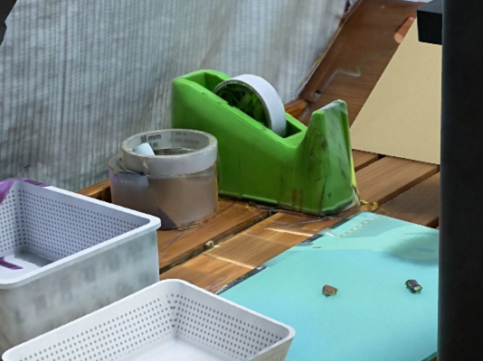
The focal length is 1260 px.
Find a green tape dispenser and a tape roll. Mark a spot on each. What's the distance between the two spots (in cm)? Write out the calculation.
Green tape dispenser: at (305, 160), depth: about 120.9 cm
Tape roll: at (191, 160), depth: about 116.9 cm
Offset across the image: about 10.5 cm
Depth offset = 120.9 - 116.9 = 4.0 cm
Straight-line distance = sqrt(offset across the image^2 + depth offset^2) = sqrt(10.5^2 + 4.0^2) = 11.2 cm
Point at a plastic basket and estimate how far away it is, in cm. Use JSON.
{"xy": [197, 327], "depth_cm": 94.0}
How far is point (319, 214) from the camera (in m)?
1.204
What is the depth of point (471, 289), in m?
0.775
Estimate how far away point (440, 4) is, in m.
1.034
